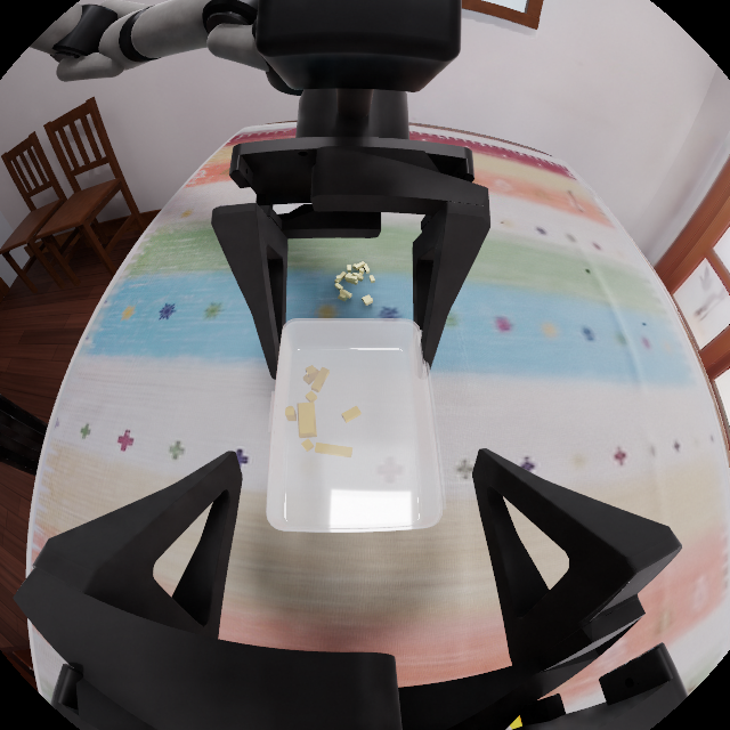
how far away is the surface at [283, 638] from the translucent box at [342, 370]
Give it in centimetres. Round it.

roughly 20 cm

camera to the surface at [557, 570] distance pls
Give it in centimetres. Round it.

About 19 cm from the camera.

is the translucent box at [342, 370] further away than 6 cm from cam
(yes/no)

Yes

Which sits closer to the camera, the surface at [340, 290] or the surface at [541, 222], in this frame?

The nearer one is the surface at [340, 290].

Which of the surface at [306, 298] and the surface at [455, 274] is at the front, depth-wise?

The surface at [455, 274] is nearer the lens.

The surface at [283, 638] — depth (centimetres)? Round it.

About 16 cm from the camera.

Estimate the camera's range to the surface at [702, 418]. Give it in centimetres. Round it.

Approximately 26 cm.

